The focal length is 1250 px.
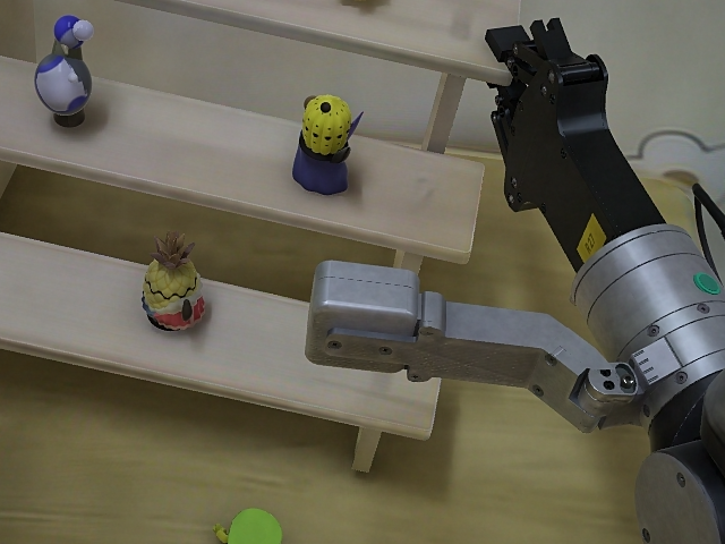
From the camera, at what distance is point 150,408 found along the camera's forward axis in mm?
672

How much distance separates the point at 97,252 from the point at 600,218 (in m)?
0.326

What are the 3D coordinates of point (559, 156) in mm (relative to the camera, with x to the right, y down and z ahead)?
(88, -51, 559)

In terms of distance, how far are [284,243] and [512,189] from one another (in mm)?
192

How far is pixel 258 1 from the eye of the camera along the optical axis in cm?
61.5

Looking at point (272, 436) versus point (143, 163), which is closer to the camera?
point (143, 163)

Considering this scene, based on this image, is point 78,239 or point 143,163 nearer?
point 143,163

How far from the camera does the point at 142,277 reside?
648 mm

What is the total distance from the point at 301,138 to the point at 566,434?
0.751 ft

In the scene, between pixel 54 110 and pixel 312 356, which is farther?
pixel 54 110

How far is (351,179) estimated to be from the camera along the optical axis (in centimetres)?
62.8

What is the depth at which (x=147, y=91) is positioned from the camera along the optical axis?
0.648 m

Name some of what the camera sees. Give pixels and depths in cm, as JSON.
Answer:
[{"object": "blue gray figurine", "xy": [71, 91], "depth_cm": 59.5}]

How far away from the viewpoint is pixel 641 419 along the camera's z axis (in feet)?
1.643

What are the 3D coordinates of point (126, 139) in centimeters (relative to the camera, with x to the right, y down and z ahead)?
(-11.7, -6.6, 62.4)

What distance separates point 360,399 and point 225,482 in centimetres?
9.0

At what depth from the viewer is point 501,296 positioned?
0.754 metres

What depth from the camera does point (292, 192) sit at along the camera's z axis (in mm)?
617
